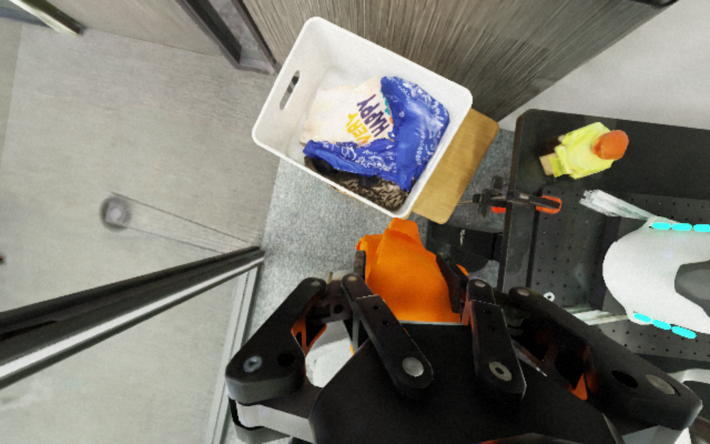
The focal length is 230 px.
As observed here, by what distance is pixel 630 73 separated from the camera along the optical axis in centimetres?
72.1

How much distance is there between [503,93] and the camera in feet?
2.405

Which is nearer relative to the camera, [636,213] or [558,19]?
[636,213]

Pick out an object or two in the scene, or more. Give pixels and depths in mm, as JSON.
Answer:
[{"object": "white bin", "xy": [323, 54], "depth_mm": 563}, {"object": "blue patterned material", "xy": [419, 125], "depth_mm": 499}, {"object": "cream printed cloth", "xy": [354, 115], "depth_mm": 515}, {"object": "clamp", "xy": [488, 197], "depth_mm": 501}]

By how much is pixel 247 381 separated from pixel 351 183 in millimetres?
498

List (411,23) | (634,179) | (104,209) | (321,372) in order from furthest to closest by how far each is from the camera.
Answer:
(104,209)
(321,372)
(411,23)
(634,179)

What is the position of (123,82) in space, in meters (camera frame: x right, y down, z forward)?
(-1.355, -0.816, 1.333)

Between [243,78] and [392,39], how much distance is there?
1.036m

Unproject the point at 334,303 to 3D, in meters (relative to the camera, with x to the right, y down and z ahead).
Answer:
(-0.010, 0.041, 0.114)

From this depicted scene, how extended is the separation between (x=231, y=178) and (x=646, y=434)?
1537 millimetres

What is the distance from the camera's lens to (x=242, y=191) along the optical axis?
1334 mm

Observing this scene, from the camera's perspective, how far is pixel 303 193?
1.311 m

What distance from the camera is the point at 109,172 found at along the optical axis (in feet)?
4.464

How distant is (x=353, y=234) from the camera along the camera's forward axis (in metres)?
1.310

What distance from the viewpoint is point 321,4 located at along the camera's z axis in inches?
23.96

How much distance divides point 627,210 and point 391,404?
60.5 cm

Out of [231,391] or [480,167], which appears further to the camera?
[480,167]

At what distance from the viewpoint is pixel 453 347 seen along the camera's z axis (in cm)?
8.1
